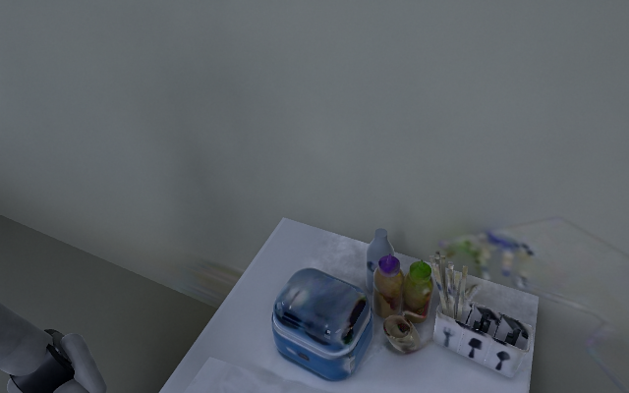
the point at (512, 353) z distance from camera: 837 mm.
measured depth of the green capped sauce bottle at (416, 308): 956 mm.
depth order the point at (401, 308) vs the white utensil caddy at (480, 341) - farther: The point at (401, 308).
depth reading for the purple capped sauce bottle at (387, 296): 954 mm.
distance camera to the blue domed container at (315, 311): 875 mm.
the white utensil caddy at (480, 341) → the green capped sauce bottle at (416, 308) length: 145 mm.
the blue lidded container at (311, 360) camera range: 906 mm.
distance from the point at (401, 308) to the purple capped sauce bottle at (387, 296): 79 mm.
